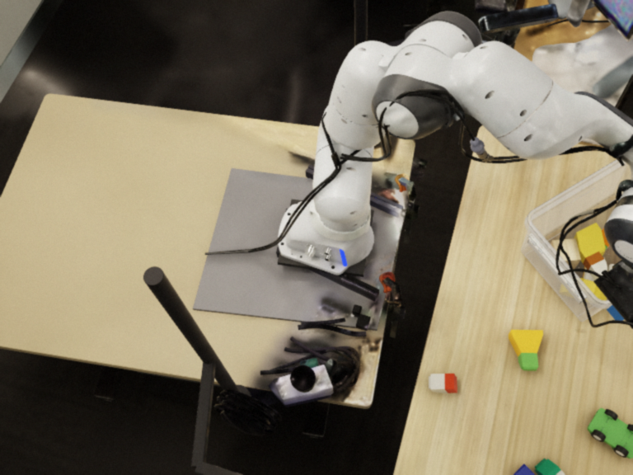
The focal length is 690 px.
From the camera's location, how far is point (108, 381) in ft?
7.502

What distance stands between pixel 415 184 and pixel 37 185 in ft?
4.606

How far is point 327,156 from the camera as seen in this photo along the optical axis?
4.201 feet

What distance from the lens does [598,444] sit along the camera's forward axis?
1354 mm

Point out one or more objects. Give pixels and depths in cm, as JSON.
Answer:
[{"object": "yellow block", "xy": [593, 252], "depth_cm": 145.7}, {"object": "green toy car", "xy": [604, 430], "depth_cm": 134.4}, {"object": "small white box", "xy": [298, 390], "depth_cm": 141.4}]

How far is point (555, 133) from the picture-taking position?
94.6 cm

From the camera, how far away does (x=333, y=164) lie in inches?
49.81

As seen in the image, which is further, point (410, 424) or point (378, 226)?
point (378, 226)

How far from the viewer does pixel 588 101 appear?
985mm

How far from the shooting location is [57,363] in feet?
7.922

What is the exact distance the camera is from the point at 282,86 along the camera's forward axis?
9.515 feet

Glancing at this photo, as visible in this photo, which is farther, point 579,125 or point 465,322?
point 465,322

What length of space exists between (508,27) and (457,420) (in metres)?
0.814

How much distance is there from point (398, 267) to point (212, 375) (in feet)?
4.550

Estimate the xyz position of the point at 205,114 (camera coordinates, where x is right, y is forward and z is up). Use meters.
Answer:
(-0.300, 1.873, 0.333)

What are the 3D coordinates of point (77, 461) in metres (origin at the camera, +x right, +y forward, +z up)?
(-0.782, 2.264, -0.731)

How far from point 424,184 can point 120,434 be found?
4.636 ft

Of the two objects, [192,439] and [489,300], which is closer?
[489,300]
